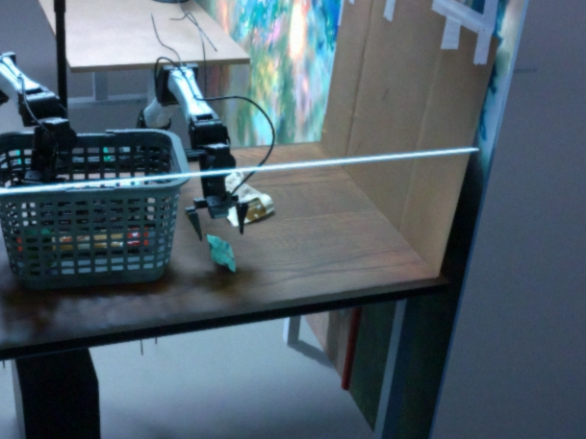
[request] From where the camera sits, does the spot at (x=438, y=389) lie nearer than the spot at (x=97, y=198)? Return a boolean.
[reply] False
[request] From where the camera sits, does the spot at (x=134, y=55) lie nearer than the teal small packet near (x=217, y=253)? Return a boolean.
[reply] False
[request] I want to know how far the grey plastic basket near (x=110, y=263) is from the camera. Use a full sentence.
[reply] The distance between the lens and the grey plastic basket near (x=110, y=263) is 191 centimetres.
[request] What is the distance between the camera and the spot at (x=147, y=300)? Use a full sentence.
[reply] Relative to the camera, the spot at (x=147, y=300) sits at a depth of 192 centimetres.
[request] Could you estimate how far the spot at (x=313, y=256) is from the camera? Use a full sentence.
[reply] The camera is separated from the spot at (x=313, y=256) by 214 centimetres.
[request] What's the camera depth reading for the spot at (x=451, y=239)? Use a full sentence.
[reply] The spot at (x=451, y=239) appears at a camera distance of 211 centimetres.
